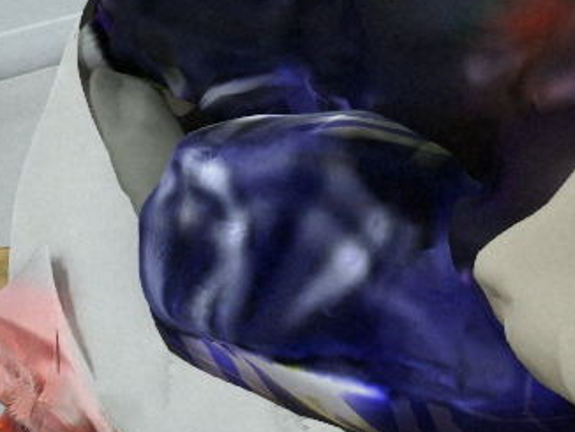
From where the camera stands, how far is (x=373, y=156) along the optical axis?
0.744 meters

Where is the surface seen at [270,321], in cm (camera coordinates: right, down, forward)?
(-0.4, 2.6, 75.0)

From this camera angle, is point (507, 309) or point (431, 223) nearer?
point (507, 309)

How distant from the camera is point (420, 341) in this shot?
732 millimetres

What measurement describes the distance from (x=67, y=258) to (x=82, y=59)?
0.214 feet

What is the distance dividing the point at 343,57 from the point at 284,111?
2.3 centimetres

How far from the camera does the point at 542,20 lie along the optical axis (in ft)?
2.405

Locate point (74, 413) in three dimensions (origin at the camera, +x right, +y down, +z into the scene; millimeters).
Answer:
(-56, 52, 808)

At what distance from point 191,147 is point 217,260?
2.9 centimetres

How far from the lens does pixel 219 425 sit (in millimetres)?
731

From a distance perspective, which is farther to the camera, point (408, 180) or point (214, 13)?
point (214, 13)

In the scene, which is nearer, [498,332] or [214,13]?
[498,332]

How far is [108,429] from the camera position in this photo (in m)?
0.783

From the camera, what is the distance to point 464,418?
2.395 feet

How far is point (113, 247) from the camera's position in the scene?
0.795 meters

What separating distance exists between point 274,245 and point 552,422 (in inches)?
3.24

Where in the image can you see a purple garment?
[295, 298]

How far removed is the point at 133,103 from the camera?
0.822 metres
